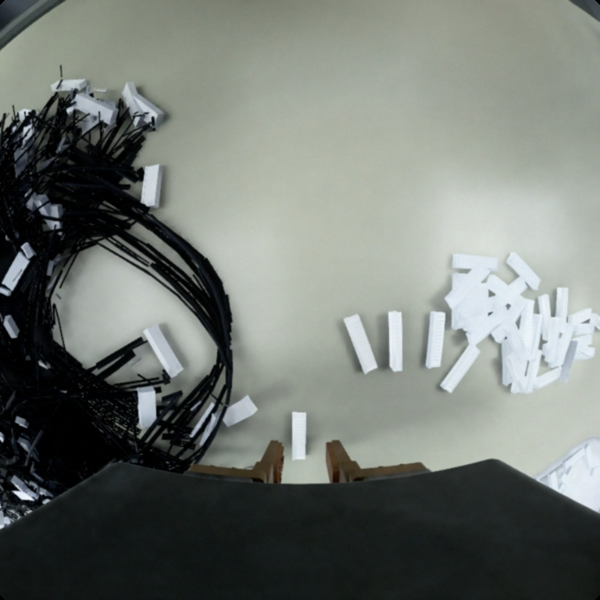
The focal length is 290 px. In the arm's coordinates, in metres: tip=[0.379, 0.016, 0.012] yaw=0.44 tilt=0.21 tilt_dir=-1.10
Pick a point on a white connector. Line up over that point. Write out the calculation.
White connector: pixel (298, 433)
Going straight down, the gripper lands at: (304, 443)
Gap right in the picture: about -0.003 m
Gap up in the picture: about 0.007 m
Picture right, in the arm's axes = (cos(yaw), sin(yaw)) = (cos(0.44), sin(0.44)) = (0.905, 0.426)
Picture up, in the arm's axes = (-sin(yaw), cos(yaw)) = (-0.426, 0.905)
Move = gap right * picture right + gap up * picture up = -0.003 * (0.905, 0.426) + 0.007 * (-0.426, 0.905) = (-0.006, 0.005) m
Goal = tip + move = (0.379, 0.016) + (-0.006, 0.005) = (0.373, 0.021) m
Length of the move = sqrt((-0.006)^2 + 0.005^2) = 0.008 m
Lined up before moving (within 0.02 m)? 0.008 < 0.02, so yes
